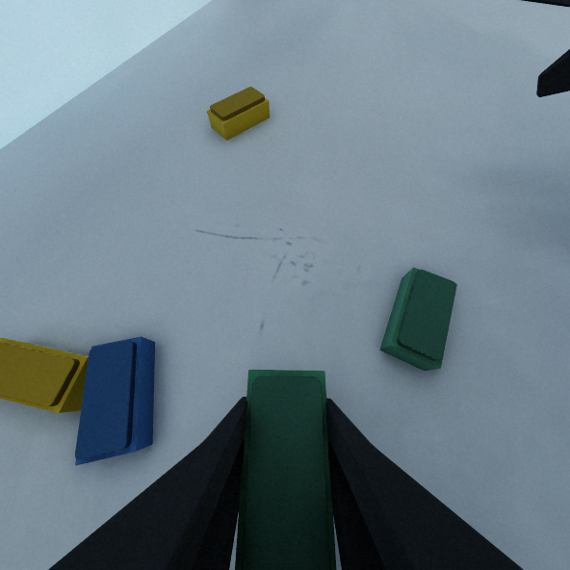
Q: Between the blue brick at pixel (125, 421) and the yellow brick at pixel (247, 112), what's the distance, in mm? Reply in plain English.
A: I'd say 296 mm.
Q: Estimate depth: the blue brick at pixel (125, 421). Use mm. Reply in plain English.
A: 133 mm.
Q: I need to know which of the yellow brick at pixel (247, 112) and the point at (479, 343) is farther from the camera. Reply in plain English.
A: The yellow brick at pixel (247, 112), it's more distant.
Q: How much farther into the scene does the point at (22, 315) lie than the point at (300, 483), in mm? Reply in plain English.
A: That's about 99 mm.
